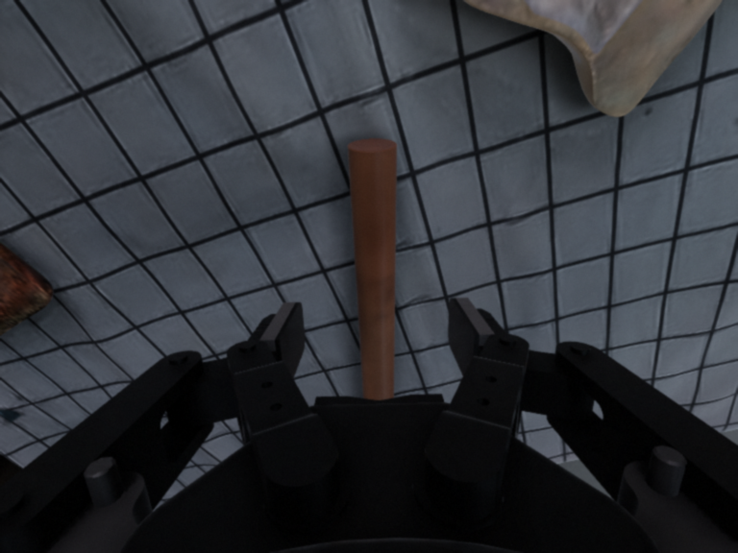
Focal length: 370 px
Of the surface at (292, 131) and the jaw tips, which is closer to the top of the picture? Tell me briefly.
The surface at (292, 131) is closer to the top edge than the jaw tips.

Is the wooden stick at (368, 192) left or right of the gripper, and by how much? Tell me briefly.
3 mm to the left or so.

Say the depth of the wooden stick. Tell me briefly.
193 mm from the camera.

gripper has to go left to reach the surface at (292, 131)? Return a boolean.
true

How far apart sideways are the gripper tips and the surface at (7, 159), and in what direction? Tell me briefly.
Something like 206 mm to the left.

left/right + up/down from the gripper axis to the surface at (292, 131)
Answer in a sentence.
The alignment correction needed for the surface at (292, 131) in the gripper's own frame is 45 mm to the left and 81 mm up.

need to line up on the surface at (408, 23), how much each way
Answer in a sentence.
Adjust 16 mm to the right and 127 mm up.

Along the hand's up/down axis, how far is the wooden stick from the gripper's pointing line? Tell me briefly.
49 mm up in the wrist view.

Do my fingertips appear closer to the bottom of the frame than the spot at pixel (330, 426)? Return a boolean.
False.

